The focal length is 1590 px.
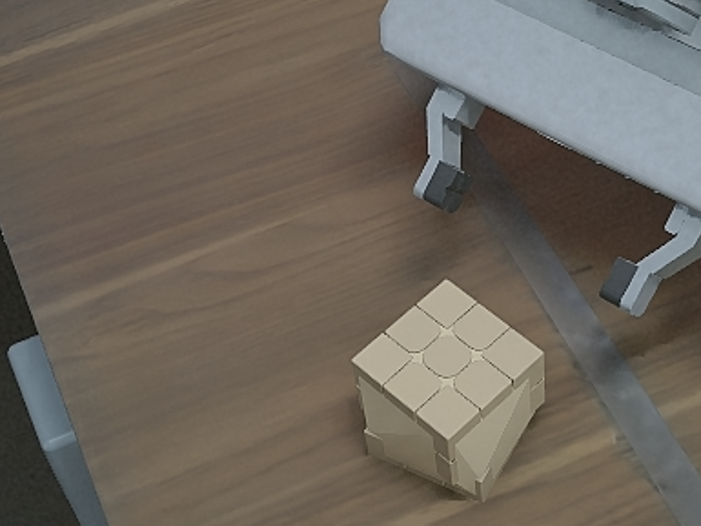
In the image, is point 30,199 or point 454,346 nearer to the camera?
point 454,346

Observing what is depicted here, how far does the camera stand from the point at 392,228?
0.75 metres

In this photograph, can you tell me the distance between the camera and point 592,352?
69.2 centimetres

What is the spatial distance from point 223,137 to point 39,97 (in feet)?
0.34

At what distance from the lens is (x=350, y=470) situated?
2.199 feet

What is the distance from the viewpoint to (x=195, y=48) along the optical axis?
83.4cm

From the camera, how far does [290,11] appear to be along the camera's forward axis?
84.3 cm

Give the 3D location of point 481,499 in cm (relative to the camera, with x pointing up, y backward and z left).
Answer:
(-9.6, -65.0, -5.3)

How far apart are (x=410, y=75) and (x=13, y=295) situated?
1144 mm

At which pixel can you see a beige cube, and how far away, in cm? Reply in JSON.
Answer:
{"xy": [452, 370], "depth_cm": 62.8}

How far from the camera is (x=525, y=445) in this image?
668mm

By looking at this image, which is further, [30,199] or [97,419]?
[30,199]

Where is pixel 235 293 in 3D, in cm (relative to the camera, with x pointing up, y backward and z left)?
(-1.4, -73.3, 5.3)

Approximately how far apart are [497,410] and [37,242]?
258mm

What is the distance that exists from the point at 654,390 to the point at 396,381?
0.12 metres

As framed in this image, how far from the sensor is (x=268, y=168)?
0.78m

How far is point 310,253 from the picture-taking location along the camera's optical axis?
743mm

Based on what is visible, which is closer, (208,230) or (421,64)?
(421,64)
